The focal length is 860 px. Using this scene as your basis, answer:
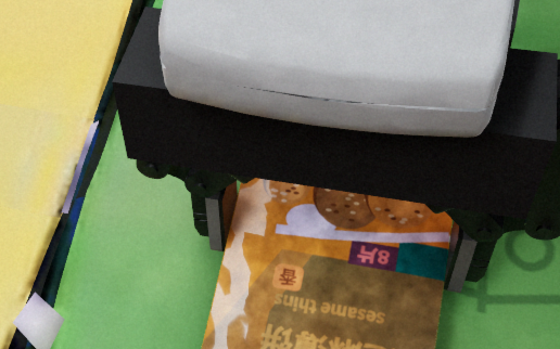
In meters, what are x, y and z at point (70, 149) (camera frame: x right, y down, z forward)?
(-0.097, -0.012, 0.390)

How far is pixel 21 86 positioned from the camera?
406mm

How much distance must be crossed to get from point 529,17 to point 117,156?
19.9cm

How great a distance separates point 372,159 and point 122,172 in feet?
0.72

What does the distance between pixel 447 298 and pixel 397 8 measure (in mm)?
217

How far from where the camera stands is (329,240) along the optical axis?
33.8 cm

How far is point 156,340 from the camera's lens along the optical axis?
349 millimetres

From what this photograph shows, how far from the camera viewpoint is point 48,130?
0.40 m

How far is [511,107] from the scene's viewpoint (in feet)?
0.58

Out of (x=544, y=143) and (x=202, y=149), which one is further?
(x=202, y=149)

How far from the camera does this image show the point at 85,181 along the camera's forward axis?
15.03 inches

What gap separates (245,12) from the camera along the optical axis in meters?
0.16

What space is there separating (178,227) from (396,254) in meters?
0.10

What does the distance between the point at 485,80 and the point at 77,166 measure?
0.27 meters

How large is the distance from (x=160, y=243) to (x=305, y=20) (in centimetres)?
22.7

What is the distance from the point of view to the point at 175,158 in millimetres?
197

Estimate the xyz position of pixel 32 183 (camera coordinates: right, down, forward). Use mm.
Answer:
(-113, 4, 383)

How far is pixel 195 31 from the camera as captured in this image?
0.16 meters

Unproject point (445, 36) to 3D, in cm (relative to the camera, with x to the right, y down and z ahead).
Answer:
(2.9, -2.4, 15.4)
